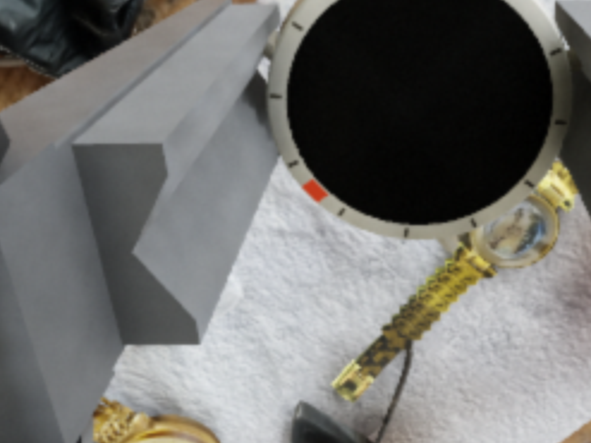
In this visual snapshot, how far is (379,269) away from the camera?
22.9 centimetres

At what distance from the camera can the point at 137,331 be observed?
0.225 feet

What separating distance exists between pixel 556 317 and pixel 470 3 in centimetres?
16.7

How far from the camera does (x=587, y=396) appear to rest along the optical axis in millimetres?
242

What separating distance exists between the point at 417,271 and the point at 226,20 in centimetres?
14.7

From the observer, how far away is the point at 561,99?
0.09 m

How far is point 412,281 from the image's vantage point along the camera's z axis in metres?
0.23

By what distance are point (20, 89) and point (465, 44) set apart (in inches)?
7.25

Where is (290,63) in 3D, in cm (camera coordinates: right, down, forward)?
(0.0, -2.2, 9.6)

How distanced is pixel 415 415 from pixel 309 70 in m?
0.19

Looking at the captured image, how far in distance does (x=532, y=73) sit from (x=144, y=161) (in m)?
0.06

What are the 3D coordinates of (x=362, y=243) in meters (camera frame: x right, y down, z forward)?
(0.023, 0.007, 0.223)

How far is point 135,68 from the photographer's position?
75mm

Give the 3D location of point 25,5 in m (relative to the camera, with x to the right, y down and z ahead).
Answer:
(-0.070, -0.058, 0.192)

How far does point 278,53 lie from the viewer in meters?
0.10

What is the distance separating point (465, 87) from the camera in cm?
9.4

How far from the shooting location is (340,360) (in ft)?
0.82
